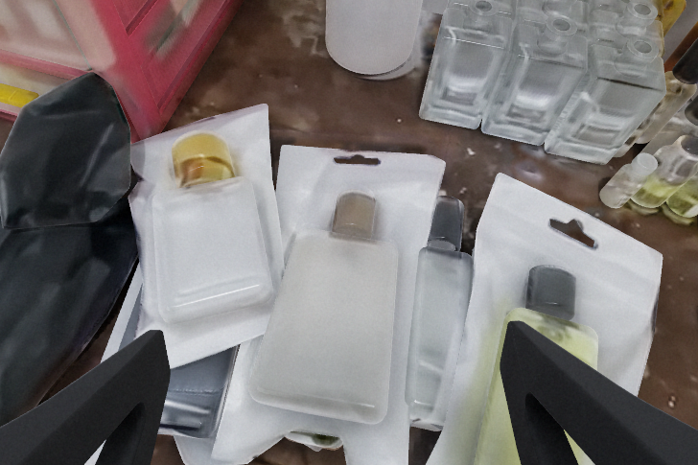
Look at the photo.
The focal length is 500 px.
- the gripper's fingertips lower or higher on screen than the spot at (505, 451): Higher.
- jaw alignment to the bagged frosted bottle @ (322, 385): Left by 0.004 metres, then down by 0.062 metres.
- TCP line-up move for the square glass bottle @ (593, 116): Right by 0.131 metres, then up by 0.001 metres.
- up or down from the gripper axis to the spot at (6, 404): Down.
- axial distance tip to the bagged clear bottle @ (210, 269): 0.078 metres.
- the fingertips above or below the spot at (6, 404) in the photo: Above.
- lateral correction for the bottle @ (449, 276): Right.
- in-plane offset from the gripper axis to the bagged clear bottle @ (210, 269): Left by 0.049 metres, then down by 0.036 metres.
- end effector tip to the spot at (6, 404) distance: 0.157 metres.
